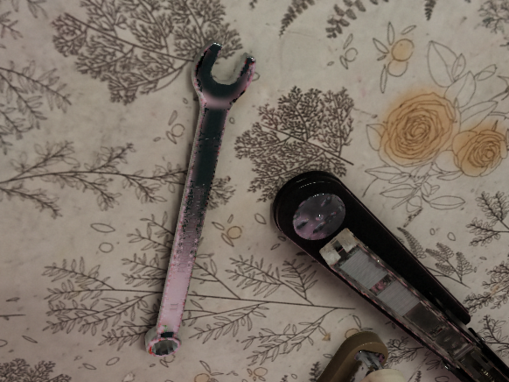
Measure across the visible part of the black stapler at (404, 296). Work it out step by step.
True size: about 3.4 cm
Opposite edges: (387, 317), (428, 269)
Size in pixels = sqrt((428 - 387)^2 + (317 - 269)^2) = 63 px
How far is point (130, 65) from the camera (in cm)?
25.8
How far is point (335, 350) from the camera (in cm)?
36.0
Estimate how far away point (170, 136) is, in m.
0.277
